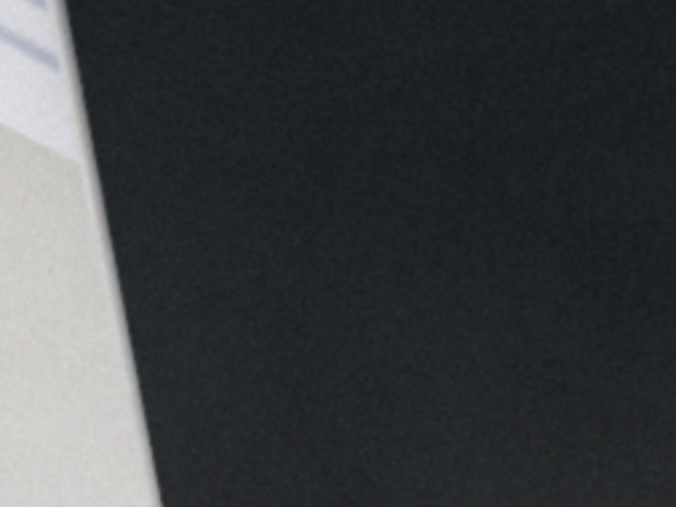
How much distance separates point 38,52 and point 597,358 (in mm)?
56

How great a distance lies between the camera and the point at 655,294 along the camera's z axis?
0.13 meters

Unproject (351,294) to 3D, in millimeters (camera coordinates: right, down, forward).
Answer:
(1, 4, 136)

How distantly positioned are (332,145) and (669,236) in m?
0.03

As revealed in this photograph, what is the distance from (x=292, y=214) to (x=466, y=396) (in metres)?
0.03

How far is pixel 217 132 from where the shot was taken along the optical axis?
4.68 inches

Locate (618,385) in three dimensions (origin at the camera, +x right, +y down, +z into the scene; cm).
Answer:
(2.6, 1.2, 14.5)

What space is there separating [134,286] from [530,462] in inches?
1.83

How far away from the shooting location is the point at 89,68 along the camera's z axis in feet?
0.37

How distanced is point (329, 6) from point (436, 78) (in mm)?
10

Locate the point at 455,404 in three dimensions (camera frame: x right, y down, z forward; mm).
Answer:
(11, 14, 150)

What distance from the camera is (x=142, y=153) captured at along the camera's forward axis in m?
0.12

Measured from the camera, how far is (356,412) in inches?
5.99

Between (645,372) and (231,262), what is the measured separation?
1.57 inches

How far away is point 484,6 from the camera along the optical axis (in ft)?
0.35

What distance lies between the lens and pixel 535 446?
0.511 feet

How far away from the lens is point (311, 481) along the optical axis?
0.540 feet

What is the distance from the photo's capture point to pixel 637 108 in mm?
113
